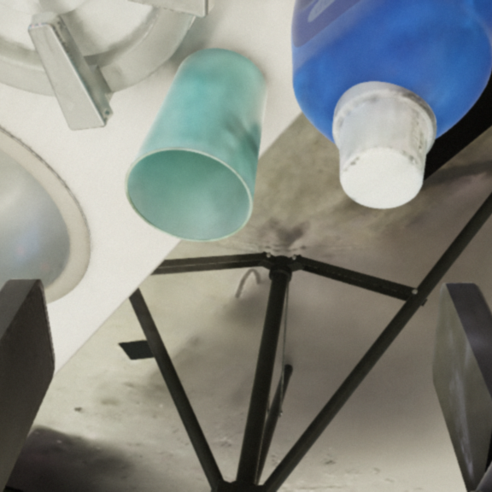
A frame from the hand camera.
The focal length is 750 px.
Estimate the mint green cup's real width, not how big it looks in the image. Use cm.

Maybe 4.2 cm.

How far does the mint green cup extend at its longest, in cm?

Looks like 7.6 cm.

